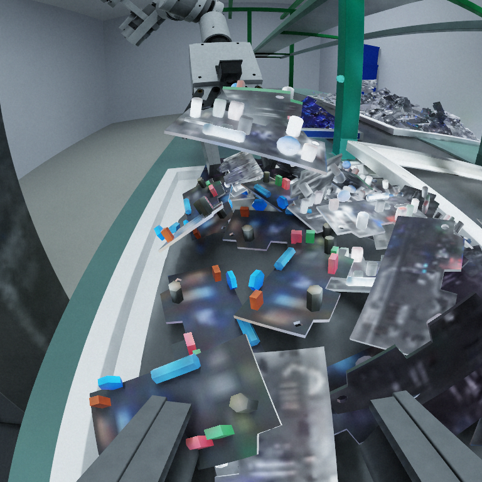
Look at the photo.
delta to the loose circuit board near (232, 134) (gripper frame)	0.7 inches to the left; 4.0 inches up; 1.9 inches forward
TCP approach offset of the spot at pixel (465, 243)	4.4 inches
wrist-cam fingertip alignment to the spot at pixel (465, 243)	6.0 inches to the right; 2.0 inches up
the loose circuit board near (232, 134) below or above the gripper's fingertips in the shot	above
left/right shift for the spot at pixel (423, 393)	2.4 inches to the right
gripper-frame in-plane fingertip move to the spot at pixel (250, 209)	0.7 inches to the left; 3.2 inches up
